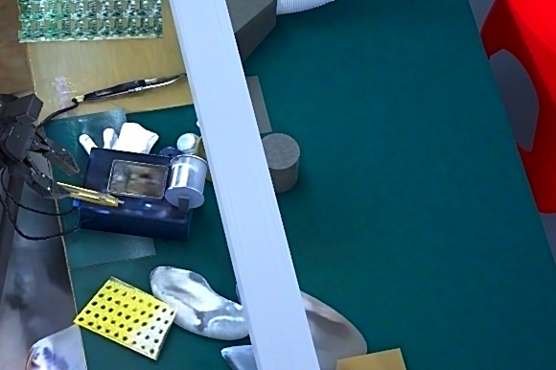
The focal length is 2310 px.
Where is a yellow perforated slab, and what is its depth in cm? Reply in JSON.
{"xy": [137, 323], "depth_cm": 402.1}
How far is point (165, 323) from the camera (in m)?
4.01
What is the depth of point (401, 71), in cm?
437.6
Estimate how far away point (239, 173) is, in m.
2.60
